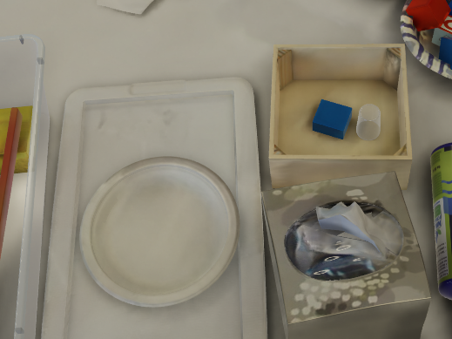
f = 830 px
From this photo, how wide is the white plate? It's about 15.2 centimetres across.
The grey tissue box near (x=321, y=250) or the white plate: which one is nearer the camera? The grey tissue box, it seems.
